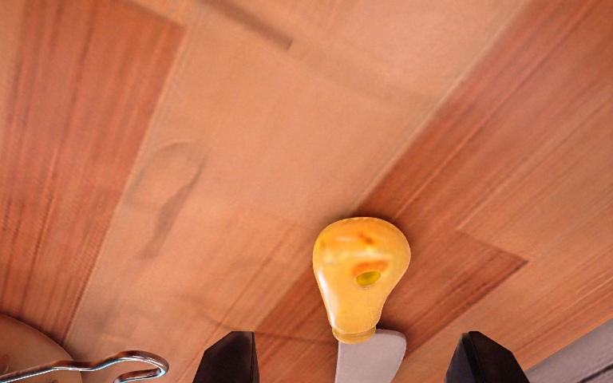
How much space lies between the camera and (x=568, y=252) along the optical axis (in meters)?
0.146

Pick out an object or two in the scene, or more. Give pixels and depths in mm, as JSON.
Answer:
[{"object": "yellow handled knife", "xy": [365, 264], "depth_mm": 128}]

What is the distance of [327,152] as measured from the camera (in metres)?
0.121

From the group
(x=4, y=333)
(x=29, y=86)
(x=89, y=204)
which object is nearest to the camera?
(x=29, y=86)

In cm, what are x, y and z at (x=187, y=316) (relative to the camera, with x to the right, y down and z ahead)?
(-4.2, 4.4, 16.7)

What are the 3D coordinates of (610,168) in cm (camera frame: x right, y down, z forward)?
(7.9, -0.6, 12.5)

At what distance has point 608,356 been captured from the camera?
0.164 m

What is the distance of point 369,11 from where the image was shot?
0.098 meters

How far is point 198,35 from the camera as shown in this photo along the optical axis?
101 mm

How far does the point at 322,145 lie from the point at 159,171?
0.044 metres

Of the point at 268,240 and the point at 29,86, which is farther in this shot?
the point at 268,240

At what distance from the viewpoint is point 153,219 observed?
136 millimetres

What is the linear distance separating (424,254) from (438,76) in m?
0.060

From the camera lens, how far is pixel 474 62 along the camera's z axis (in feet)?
0.345

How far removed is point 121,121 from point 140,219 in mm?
33

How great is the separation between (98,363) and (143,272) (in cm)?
3.1

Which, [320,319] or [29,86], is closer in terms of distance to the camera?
[29,86]

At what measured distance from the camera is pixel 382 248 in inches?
4.97
